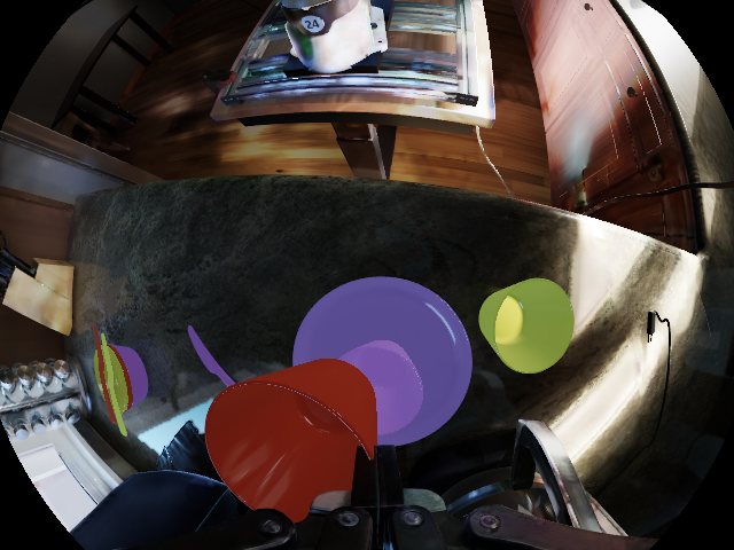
**Question:** Camera distance of the purple utensil at pixel (202,350)?
A. 12.4 inches
B. 26.1 inches
**Answer:** A

**Question:** in the picture how much farther away the wooden knife block at pixel (63,287) is than the point at (390,489)
A. 11.8 inches
B. 6.7 inches
**Answer:** A

**Question:** How far is the yellow-green cup at pixel (530,322) from the wooden knife block at pixel (63,287)?
A. 36.2 inches
B. 7.5 inches
C. 16.5 inches
D. 79.2 inches
**Answer:** A

**Question:** The point at (377,450) or the red-orange utensil at pixel (102,377): which one is farther away from the camera?
A. the red-orange utensil at pixel (102,377)
B. the point at (377,450)
**Answer:** A

